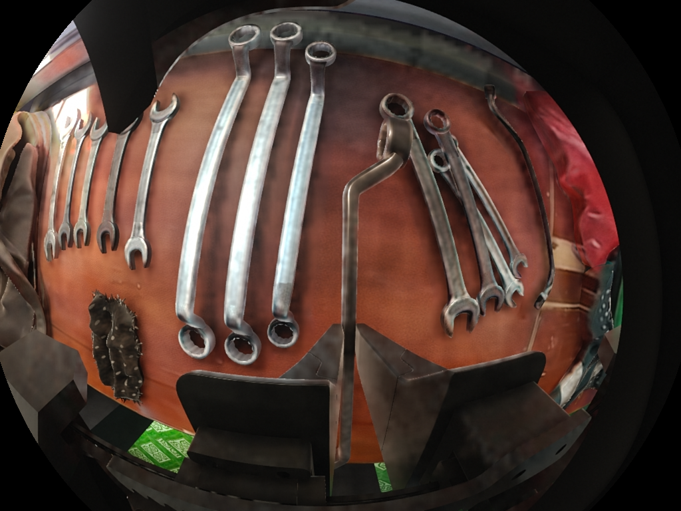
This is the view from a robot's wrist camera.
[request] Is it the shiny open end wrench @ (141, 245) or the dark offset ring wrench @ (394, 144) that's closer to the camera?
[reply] The dark offset ring wrench
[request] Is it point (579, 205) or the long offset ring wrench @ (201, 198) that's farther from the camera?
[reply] Point (579, 205)
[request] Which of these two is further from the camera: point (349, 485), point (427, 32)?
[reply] Point (349, 485)
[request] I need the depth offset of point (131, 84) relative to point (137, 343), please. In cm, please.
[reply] About -12.9 cm
